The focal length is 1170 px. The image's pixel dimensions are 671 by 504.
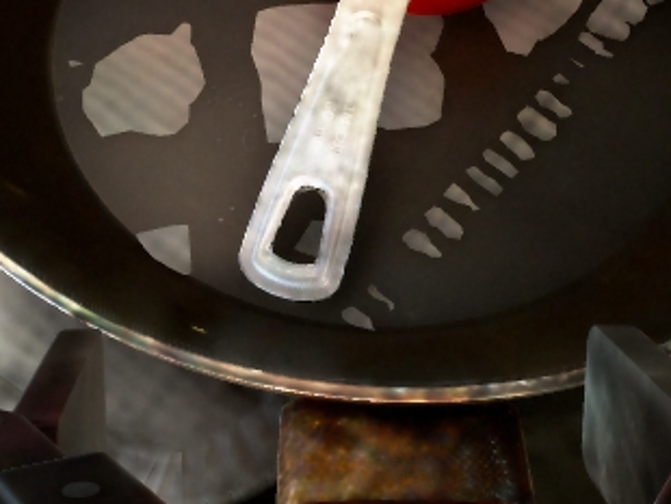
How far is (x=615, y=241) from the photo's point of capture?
0.23 meters

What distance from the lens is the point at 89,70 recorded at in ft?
0.81

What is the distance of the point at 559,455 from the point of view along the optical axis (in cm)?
21.7

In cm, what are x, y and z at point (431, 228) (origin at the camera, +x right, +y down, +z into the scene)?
(1.9, -0.5, 22.8)

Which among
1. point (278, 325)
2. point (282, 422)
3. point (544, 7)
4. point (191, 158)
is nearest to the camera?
point (282, 422)

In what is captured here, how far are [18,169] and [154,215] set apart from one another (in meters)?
0.03

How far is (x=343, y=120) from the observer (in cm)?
22.0

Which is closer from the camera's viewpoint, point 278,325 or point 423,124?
point 278,325

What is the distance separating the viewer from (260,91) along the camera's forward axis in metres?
0.24

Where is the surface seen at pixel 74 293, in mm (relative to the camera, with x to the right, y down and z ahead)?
(-43, 7, 191)

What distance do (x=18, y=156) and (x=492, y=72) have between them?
0.327 feet

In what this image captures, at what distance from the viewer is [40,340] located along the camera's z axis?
0.21 meters

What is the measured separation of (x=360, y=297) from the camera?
22.0 centimetres

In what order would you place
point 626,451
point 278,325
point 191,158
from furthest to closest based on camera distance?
point 191,158
point 278,325
point 626,451

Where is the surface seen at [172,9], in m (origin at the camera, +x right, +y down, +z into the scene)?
(-0.036, -0.053, 0.254)

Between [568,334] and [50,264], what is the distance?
3.57 inches

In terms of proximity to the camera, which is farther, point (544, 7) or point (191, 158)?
point (544, 7)

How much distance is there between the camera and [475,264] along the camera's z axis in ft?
0.74

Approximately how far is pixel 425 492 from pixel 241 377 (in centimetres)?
3.1

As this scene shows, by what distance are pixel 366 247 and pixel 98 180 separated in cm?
5.5

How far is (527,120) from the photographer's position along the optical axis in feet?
0.79

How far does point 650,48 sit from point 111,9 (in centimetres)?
11.7
